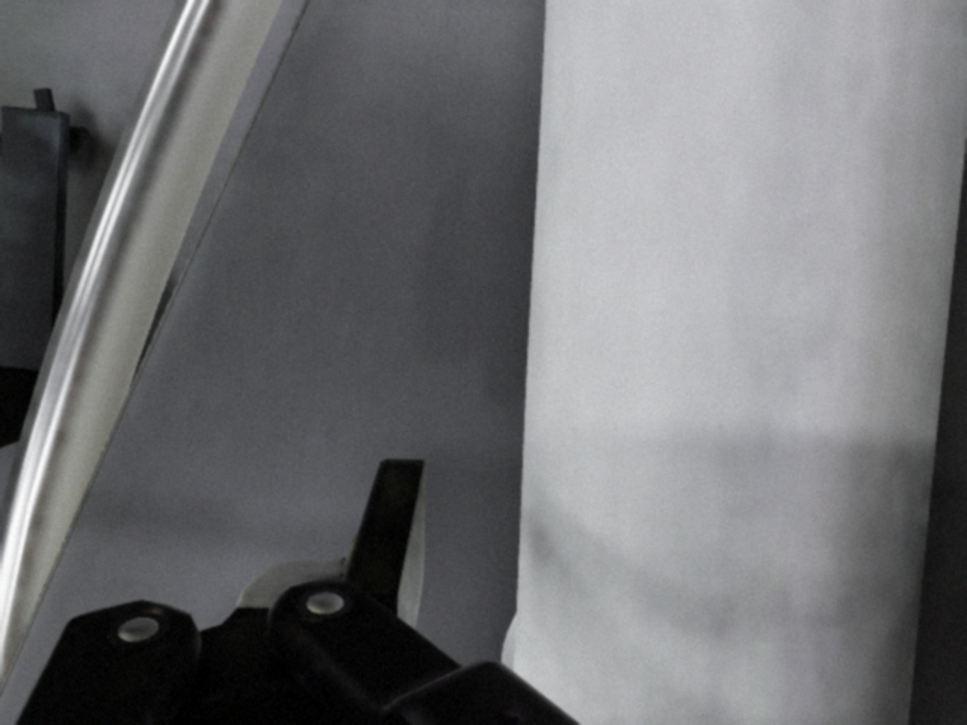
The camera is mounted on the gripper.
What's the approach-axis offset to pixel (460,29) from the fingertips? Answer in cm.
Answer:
Around 5.3 centimeters
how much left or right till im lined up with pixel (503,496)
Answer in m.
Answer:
0.030 meters left
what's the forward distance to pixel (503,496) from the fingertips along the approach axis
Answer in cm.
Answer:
Around 3.2 centimeters
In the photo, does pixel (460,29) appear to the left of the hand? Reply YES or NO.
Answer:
YES
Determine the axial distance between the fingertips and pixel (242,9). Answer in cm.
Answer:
Around 14.2 centimeters
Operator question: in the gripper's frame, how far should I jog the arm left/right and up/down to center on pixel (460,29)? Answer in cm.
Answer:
3.9 centimeters left; 7.1 centimeters up
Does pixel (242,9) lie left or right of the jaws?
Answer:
Left
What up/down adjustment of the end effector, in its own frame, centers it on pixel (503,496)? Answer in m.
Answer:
0.017 meters down
